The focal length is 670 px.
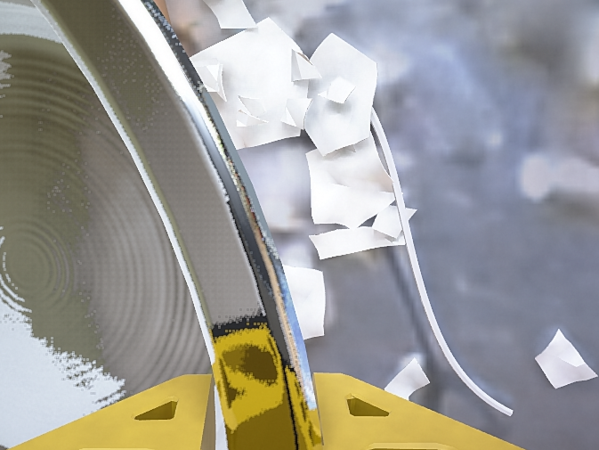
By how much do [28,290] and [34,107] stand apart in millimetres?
48

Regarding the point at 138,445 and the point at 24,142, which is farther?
the point at 24,142

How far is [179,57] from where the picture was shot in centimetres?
6.3

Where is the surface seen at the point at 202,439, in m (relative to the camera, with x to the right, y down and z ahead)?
(-0.011, 0.024, 0.074)

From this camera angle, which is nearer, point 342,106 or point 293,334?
point 293,334

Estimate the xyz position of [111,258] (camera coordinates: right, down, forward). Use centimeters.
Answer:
(-4.6, 0.8, 16.4)

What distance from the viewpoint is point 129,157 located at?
0.514ft

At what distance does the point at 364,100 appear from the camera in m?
0.189

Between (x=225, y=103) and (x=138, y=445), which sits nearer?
(x=138, y=445)

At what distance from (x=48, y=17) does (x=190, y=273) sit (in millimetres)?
29

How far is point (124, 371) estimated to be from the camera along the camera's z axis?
0.560 ft

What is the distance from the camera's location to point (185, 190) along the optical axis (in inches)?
2.56

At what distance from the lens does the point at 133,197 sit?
0.159 m

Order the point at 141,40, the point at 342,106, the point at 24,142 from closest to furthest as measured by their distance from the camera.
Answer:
the point at 141,40, the point at 24,142, the point at 342,106

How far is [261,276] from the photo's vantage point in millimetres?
65

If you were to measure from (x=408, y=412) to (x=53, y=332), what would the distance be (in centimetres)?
12.1

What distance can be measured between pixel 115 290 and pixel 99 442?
0.318 feet

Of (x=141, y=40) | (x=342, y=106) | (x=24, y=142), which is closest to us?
(x=141, y=40)

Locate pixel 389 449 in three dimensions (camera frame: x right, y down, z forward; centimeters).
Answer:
(1.0, 2.4, 7.3)

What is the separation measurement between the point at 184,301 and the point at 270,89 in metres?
0.070

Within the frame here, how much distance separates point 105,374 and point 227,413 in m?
0.113

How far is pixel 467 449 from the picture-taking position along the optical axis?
72 millimetres

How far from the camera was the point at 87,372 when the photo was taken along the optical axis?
17.4 cm
